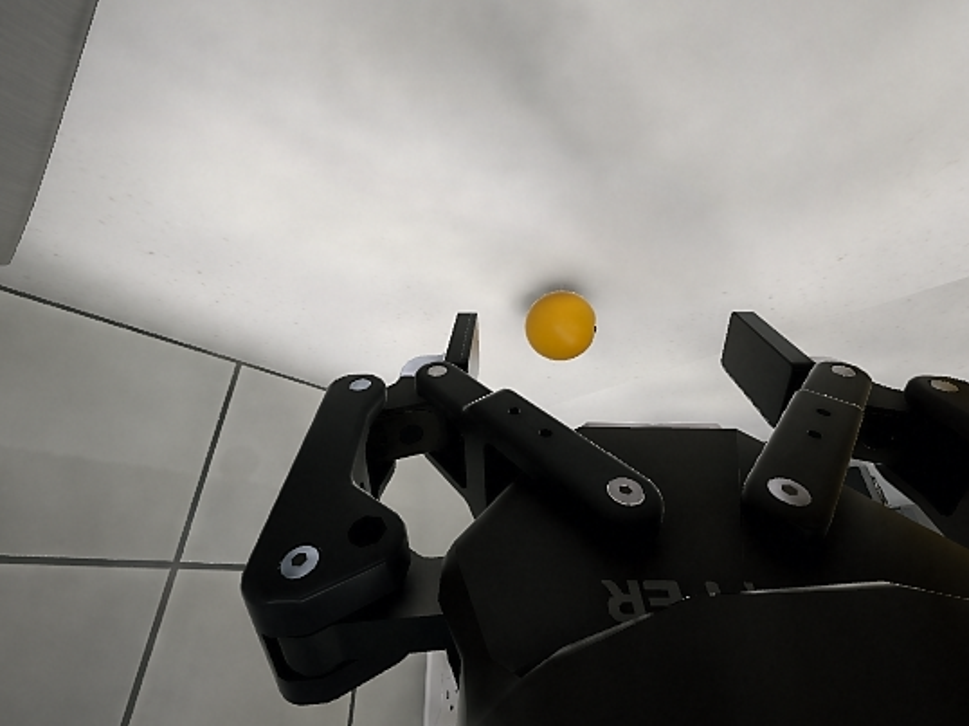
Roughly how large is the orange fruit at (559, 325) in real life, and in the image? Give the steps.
Real size: about 5.9 cm
Edges: (524, 325), (595, 325)
Apparent size = 595 - 524 = 71 px
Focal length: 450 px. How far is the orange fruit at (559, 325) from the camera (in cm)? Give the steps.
Depth = focal length * real size / apparent size = 450 * 5.9 / 71 = 37.4 cm
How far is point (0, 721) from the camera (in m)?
0.302
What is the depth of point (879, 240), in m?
0.342
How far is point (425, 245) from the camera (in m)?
0.343
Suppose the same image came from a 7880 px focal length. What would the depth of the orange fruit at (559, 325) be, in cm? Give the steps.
Depth = focal length * real size / apparent size = 7880 * 5.9 / 71 = 654.8 cm
